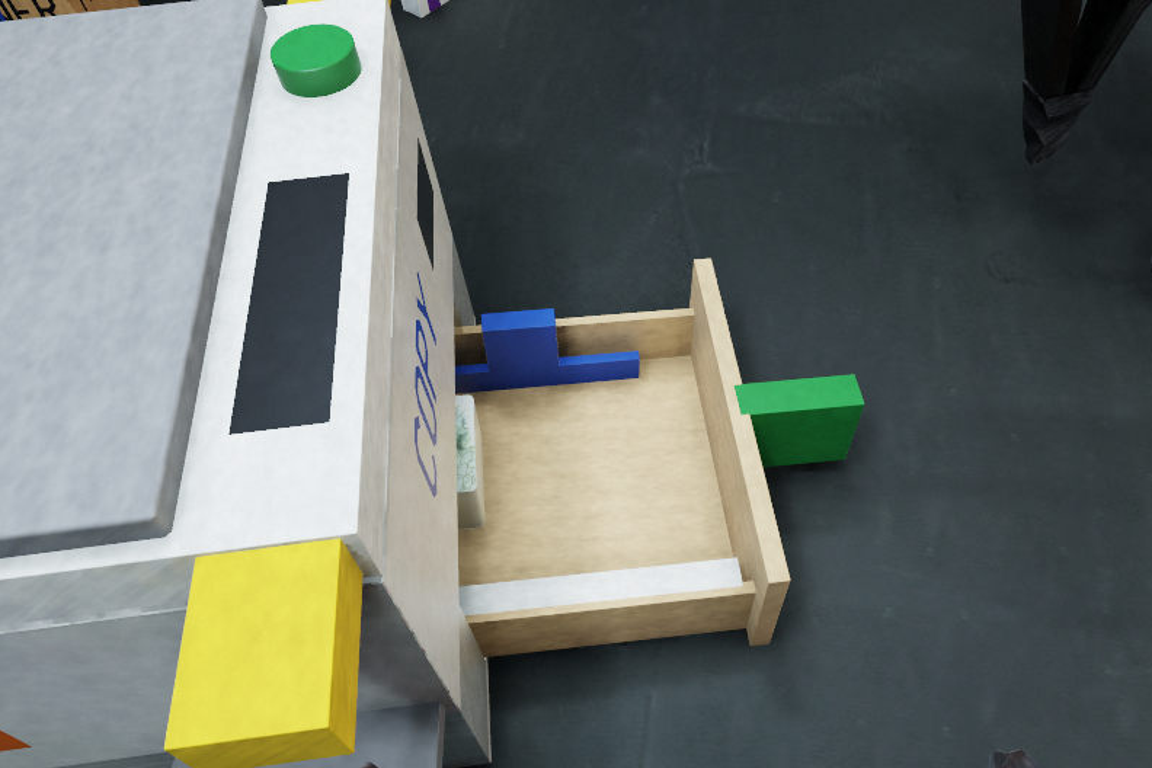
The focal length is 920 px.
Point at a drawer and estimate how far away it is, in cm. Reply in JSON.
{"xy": [652, 424], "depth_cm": 31.5}
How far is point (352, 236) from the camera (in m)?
0.192
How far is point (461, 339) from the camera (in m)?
0.311
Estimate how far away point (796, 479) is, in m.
0.306
